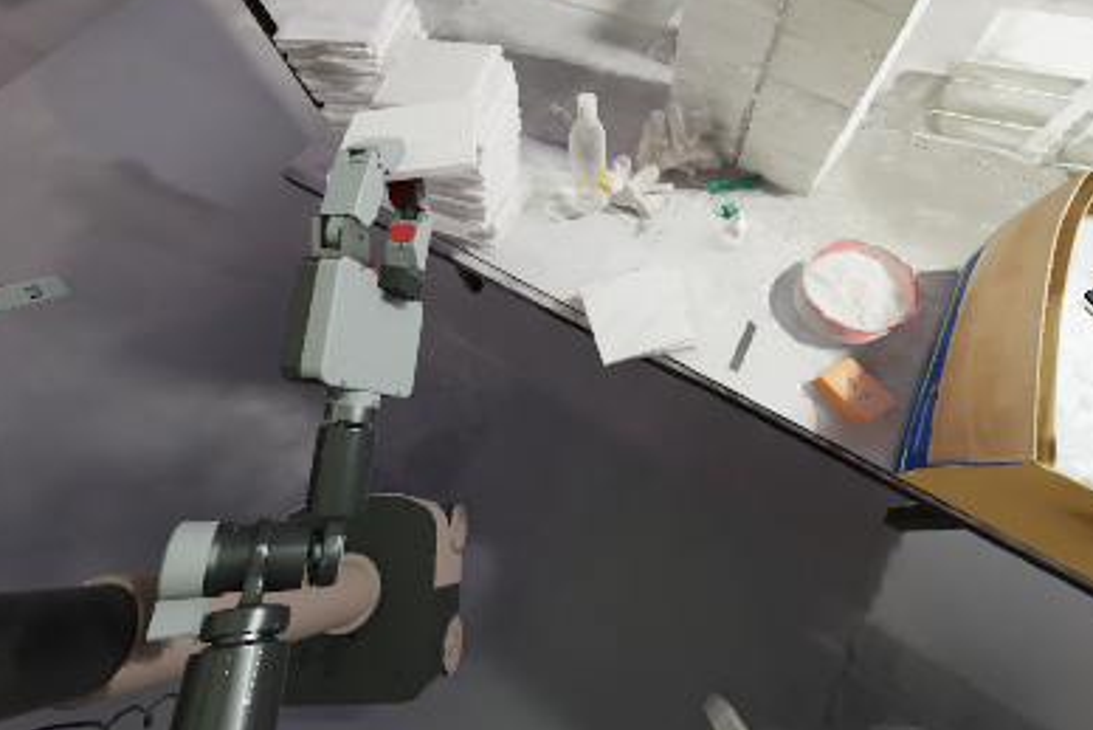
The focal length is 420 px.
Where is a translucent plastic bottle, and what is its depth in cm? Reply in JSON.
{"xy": [590, 153], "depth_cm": 69.4}
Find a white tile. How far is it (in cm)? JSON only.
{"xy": [426, 150], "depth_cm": 44.8}
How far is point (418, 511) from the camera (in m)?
1.180
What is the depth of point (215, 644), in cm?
32.1
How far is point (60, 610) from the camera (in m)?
0.506
